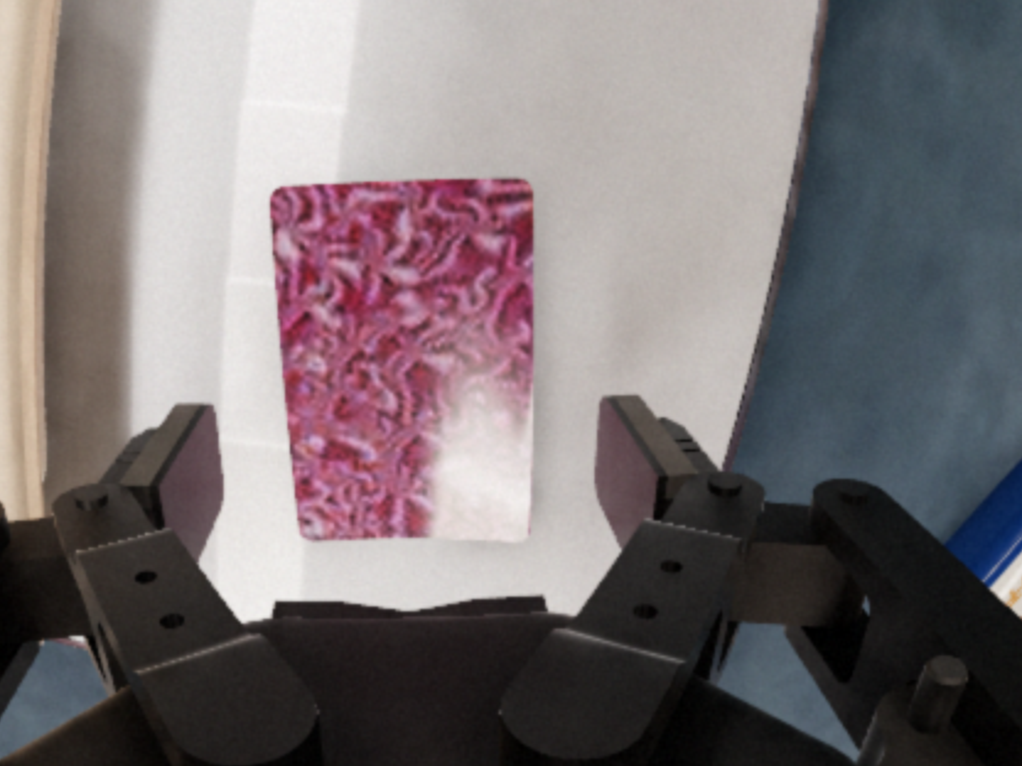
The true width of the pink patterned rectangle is 5.7 centimetres.
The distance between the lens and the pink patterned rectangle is 17.8 centimetres.
